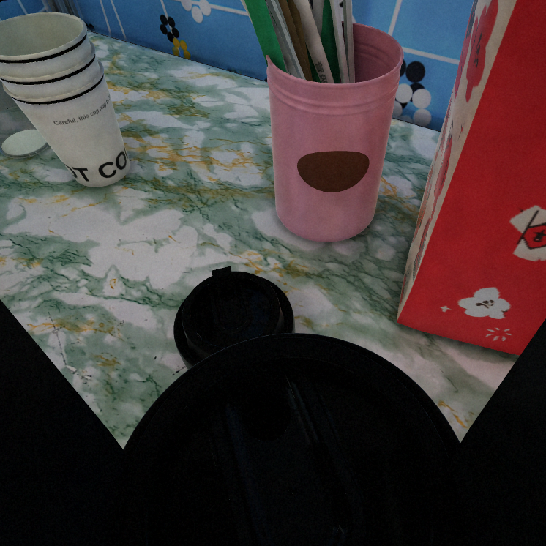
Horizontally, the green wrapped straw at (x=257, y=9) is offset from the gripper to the left.
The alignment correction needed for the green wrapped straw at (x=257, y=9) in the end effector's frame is 30 mm left and 256 mm up.
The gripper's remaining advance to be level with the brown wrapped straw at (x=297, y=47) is 203 mm.
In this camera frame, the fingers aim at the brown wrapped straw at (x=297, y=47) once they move up.
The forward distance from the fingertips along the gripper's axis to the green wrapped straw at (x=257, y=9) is 163 mm.
